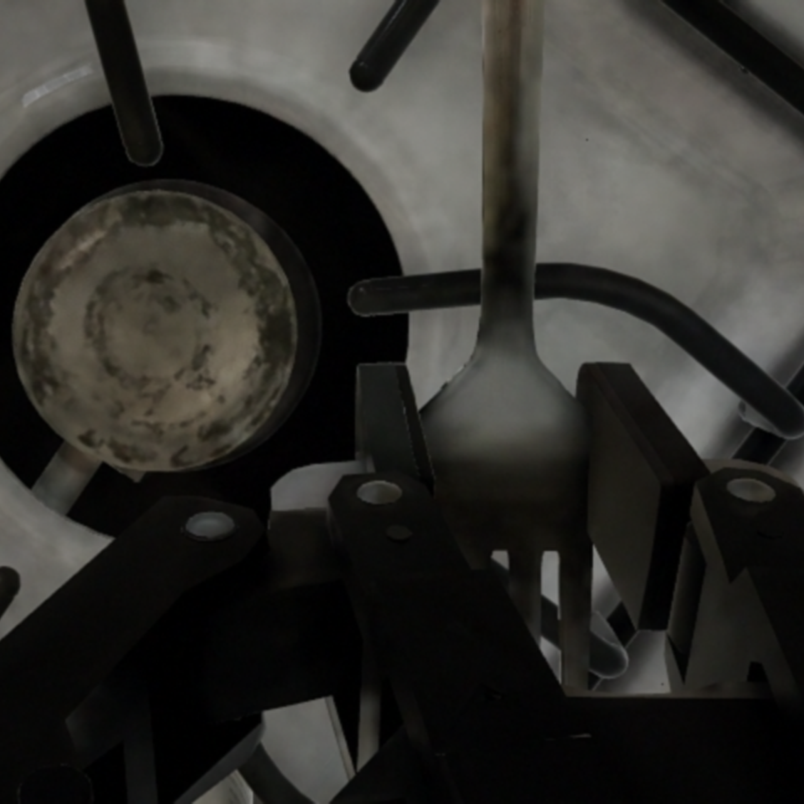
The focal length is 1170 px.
Query: How far ahead, along the approach direction, is the stove grate located at (781, 407) from the gripper fingers? (in millimetres) Reply in plain English.
Result: Looks like 34 mm.
Query: Exercise: find the lateral displacement from the fingertips to the stove grate located at (781, 407). (in millimetres) Reply in plain English.
Result: That's 60 mm right.
